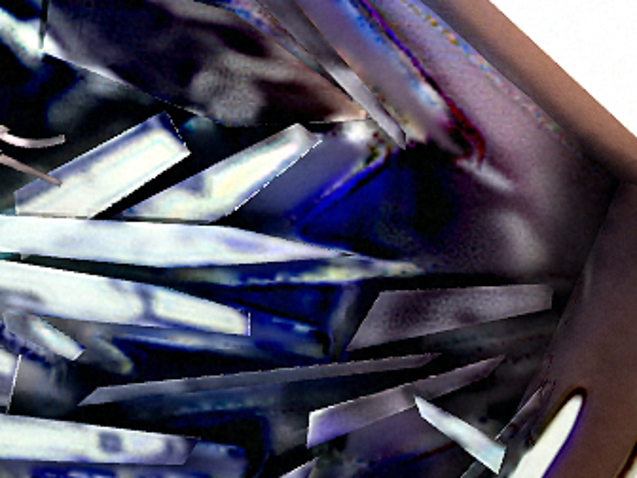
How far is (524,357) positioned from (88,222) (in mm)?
175

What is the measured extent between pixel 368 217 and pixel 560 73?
120 mm

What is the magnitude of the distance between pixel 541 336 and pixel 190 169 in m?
0.149

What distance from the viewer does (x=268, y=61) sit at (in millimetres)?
1571

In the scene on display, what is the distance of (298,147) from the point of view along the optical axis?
1552mm

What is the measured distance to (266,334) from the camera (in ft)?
5.172

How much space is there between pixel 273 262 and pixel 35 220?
0.096m

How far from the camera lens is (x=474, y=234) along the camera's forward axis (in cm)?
157.7

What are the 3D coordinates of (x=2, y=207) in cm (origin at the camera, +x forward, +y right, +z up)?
(157.6, -12.1, 1.2)

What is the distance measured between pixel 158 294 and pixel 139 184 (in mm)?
42

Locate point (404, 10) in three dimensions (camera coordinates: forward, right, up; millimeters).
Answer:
(1578, 33, 87)

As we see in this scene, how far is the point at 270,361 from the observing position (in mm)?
1576

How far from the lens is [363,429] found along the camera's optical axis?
1576 millimetres

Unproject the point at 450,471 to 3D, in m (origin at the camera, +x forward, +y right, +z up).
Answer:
(1.576, 0.050, -0.089)

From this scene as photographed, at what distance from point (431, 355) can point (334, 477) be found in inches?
2.48

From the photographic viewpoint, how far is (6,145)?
1.577 metres

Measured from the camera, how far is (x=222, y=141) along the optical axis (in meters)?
1.577

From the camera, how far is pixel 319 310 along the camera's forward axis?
157.7cm
